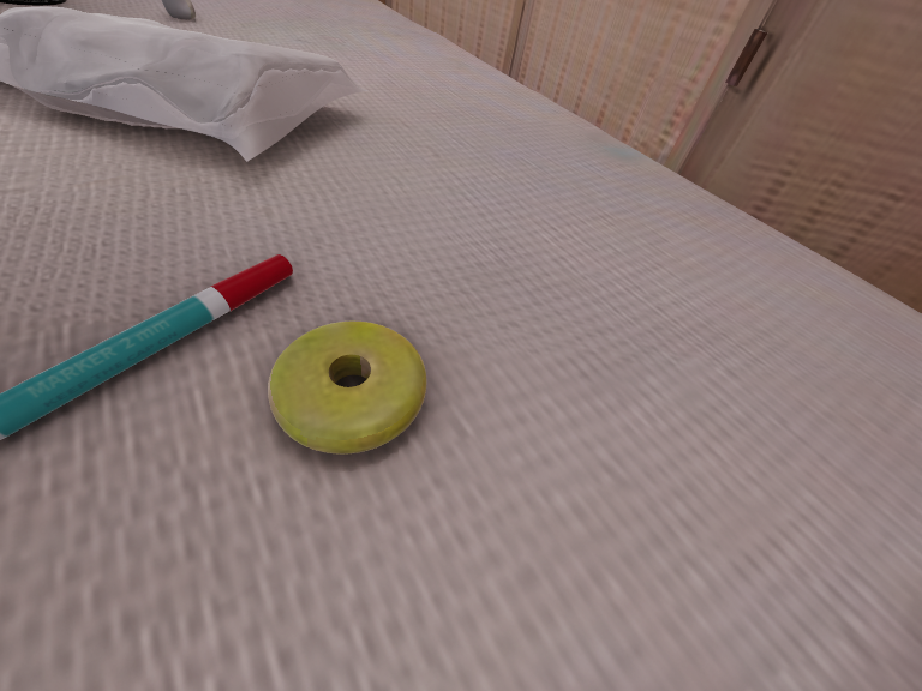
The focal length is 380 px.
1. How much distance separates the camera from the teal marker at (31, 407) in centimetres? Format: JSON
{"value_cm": 14.2}
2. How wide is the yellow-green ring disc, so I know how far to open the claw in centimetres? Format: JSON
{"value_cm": 6.5}
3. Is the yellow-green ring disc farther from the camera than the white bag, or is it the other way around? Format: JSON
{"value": "white bag"}
